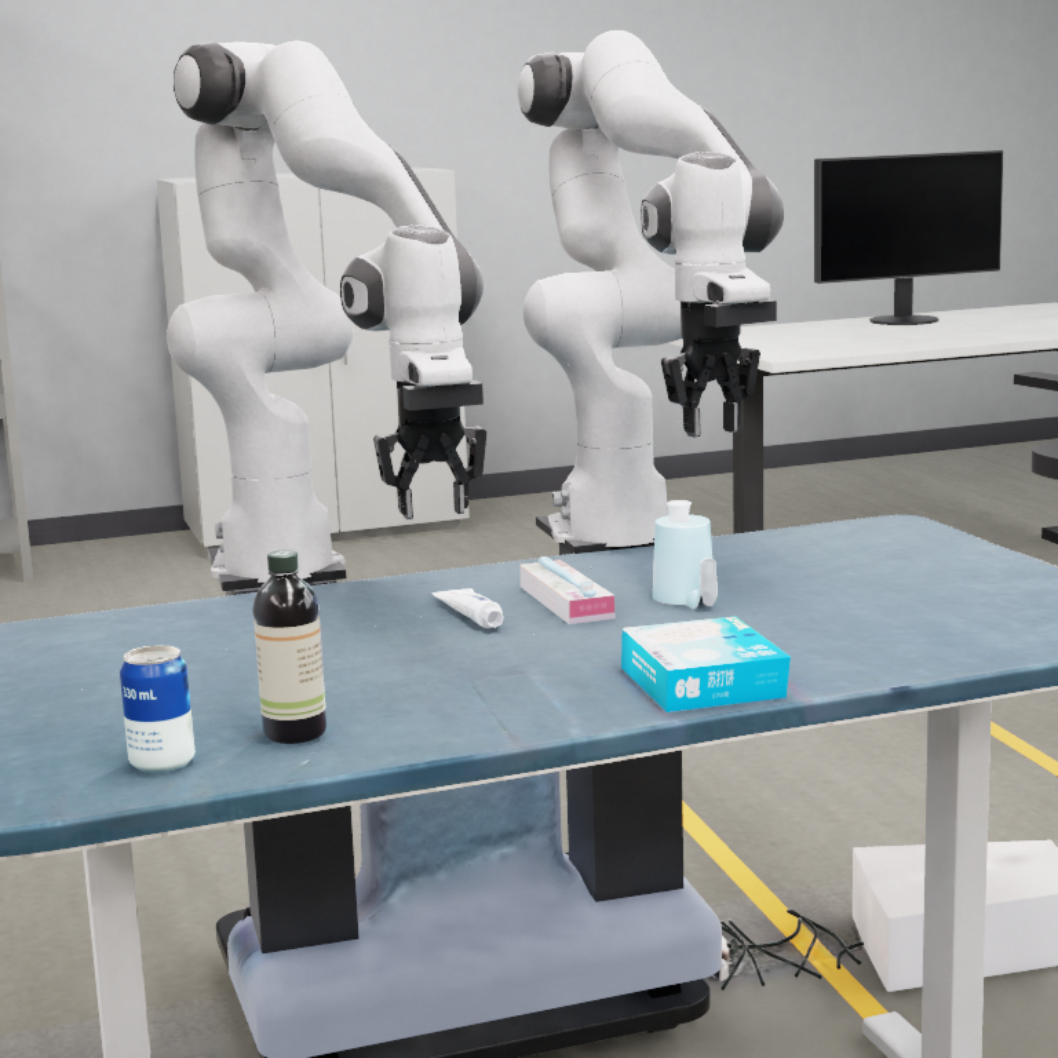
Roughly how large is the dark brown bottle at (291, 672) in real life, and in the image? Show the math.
Real span ≈ 17.6 cm
Endpoints: (283, 573), (297, 743)
Span in the image = √((297 - 283)² + (743 - 573)²) = 171 px
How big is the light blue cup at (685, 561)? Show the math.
Real span ≈ 10.5 cm
Endpoints: (685, 522), (685, 604)
Span in the image = 604 - 522 = 82 px
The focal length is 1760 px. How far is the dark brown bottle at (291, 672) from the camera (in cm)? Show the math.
Depth = focal length × real span / span in the image = 1760 × 17.6 / 171 = 181.1 cm
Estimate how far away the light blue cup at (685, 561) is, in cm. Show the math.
Depth = focal length × real span / span in the image = 1760 × 10.5 / 82 = 225.4 cm
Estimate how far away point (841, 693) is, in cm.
188.8
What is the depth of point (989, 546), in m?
2.481
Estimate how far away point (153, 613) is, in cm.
228.9
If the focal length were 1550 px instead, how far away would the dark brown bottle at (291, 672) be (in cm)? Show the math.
Depth = focal length × real span / span in the image = 1550 × 17.6 / 171 = 159.5 cm
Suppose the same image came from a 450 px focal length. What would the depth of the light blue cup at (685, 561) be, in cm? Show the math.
Depth = focal length × real span / span in the image = 450 × 10.5 / 82 = 57.6 cm
